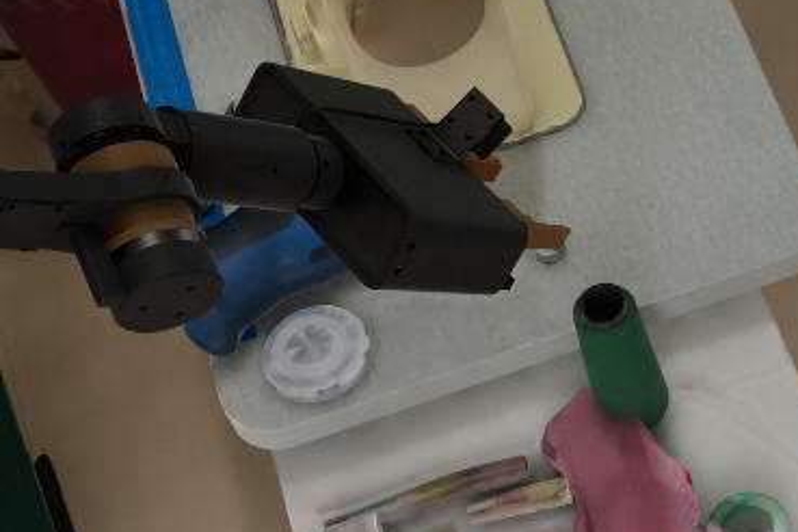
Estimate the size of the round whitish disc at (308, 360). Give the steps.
Real span ≈ 6.8 cm
Edges: (278, 391), (354, 316)
Span in the image = sqrt((354 - 278)^2 + (391 - 316)^2) = 107 px
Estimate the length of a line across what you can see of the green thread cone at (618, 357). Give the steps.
Real span ≈ 4.3 cm
Edges: (586, 369), (653, 345)
Span in the image = sqrt((653 - 586)^2 + (369 - 345)^2) = 71 px
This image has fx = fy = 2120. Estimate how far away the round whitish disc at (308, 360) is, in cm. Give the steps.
Distance = focal length * real span / span in the image = 2120 * 6.8 / 107 = 134.7 cm
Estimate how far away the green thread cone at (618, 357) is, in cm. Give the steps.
Distance = focal length * real span / span in the image = 2120 * 4.3 / 71 = 128.4 cm
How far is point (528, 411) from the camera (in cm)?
134.2
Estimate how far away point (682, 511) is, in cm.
126.6
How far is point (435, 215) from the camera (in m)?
1.04
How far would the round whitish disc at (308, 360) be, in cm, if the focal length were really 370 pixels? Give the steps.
Distance = focal length * real span / span in the image = 370 * 6.8 / 107 = 23.5 cm
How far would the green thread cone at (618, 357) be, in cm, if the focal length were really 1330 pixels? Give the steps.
Distance = focal length * real span / span in the image = 1330 * 4.3 / 71 = 80.5 cm
